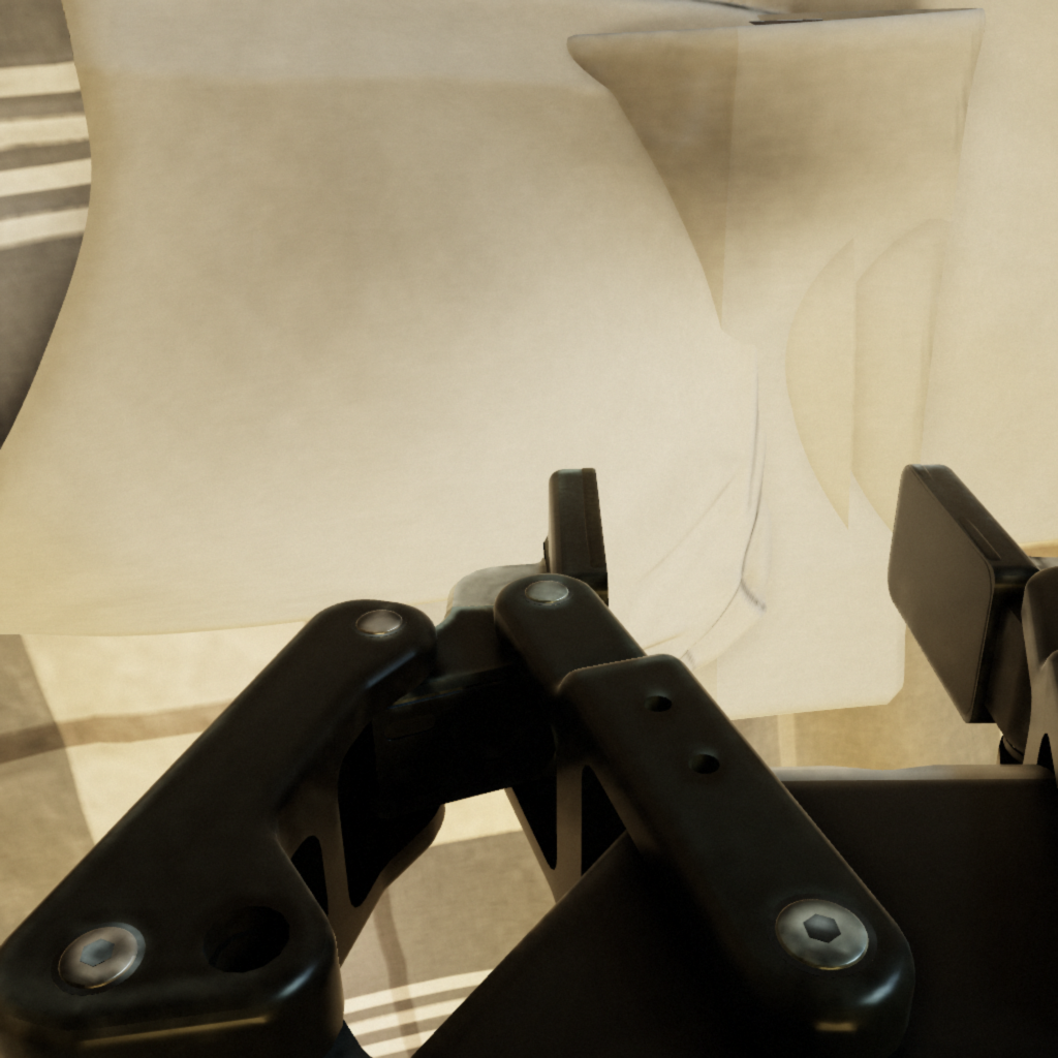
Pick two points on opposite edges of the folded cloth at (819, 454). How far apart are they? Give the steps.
Real span ≈ 17.6 cm
Edge pixels: (774, 14), (845, 707)
Apparent span = √((845 − 774)² + (707 − 14)²) = 697 px
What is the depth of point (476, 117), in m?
0.229
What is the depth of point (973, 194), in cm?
28.4
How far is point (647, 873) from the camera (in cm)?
8.7
